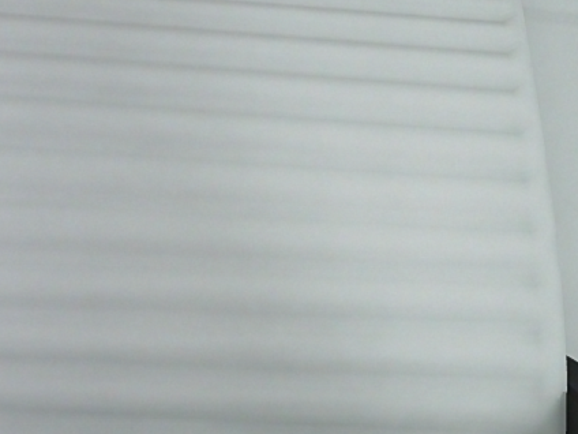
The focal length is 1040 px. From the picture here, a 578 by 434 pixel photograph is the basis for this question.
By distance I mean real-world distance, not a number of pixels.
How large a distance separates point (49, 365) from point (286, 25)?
0.101ft

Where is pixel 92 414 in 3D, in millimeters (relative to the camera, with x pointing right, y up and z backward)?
(-13, -13, -70)

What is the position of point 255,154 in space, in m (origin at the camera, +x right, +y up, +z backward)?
(-0.002, 0.004, -0.072)

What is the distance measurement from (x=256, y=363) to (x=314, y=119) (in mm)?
18

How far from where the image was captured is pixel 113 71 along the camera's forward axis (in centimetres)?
7.3

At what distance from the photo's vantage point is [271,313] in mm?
70

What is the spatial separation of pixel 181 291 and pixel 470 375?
0.81 inches

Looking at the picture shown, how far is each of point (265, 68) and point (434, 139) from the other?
13 mm

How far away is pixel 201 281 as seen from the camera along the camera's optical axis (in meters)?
0.069

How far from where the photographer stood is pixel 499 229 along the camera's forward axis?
0.073 meters

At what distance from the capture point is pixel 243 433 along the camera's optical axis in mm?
71

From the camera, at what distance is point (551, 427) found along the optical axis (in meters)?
0.071

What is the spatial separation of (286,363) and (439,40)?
1.12 inches

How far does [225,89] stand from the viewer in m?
0.074

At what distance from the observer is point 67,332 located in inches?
2.69

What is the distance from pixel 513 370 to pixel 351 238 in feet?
0.047

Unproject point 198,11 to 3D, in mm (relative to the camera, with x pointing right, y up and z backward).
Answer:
(-7, 15, -78)

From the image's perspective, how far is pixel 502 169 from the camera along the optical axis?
7.5 centimetres
